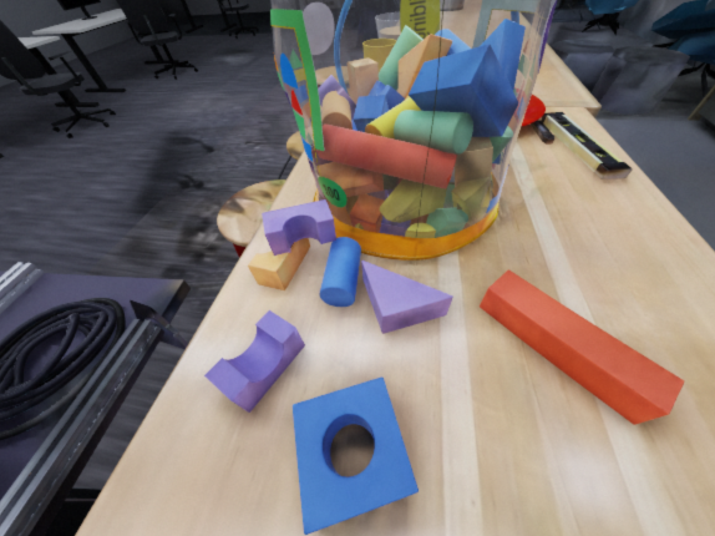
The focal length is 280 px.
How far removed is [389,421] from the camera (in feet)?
0.69

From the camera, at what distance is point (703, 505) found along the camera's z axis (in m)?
0.20

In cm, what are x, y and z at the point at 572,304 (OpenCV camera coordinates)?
(23.6, 4.0, 30.1)

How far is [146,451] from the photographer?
0.24 metres

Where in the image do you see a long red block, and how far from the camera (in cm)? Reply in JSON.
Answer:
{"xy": [548, 329], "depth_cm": 24.6}

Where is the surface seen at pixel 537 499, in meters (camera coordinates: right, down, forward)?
(0.131, 0.168, 0.207)

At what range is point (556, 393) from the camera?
24.8cm

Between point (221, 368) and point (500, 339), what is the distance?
265 millimetres

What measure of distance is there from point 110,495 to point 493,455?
11.86 inches

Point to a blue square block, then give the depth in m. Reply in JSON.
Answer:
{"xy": [313, 415], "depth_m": 0.217}

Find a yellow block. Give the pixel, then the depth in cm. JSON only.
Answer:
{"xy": [280, 267], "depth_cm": 31.7}

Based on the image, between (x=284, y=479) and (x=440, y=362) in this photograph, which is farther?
(x=440, y=362)

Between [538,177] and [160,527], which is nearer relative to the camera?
[160,527]

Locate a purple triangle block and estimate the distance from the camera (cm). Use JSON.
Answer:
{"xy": [421, 306], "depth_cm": 27.0}

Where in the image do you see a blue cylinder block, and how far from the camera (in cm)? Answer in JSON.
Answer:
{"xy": [339, 291], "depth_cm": 29.3}

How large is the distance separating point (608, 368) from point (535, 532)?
132 mm

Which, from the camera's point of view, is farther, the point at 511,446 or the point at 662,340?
the point at 662,340

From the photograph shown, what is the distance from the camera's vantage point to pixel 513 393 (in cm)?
25.1

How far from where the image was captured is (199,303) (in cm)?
159.8

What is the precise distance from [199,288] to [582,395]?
1813 millimetres

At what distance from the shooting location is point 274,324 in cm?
26.7

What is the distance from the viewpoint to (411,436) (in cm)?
23.6

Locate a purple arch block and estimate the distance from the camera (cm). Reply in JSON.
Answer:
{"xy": [232, 375], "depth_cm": 24.0}
